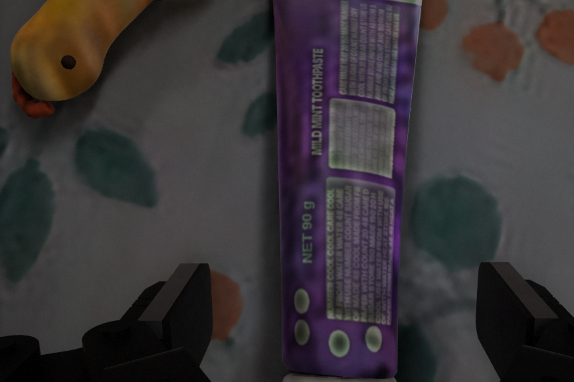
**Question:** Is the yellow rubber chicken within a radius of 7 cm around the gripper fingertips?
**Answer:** no

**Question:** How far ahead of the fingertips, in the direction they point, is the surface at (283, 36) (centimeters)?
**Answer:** approximately 4.6 cm

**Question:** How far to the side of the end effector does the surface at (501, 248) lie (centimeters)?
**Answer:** right 5.1 cm

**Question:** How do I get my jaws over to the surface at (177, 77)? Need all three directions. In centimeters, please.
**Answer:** left 5.5 cm, up 5.6 cm and forward 5.0 cm

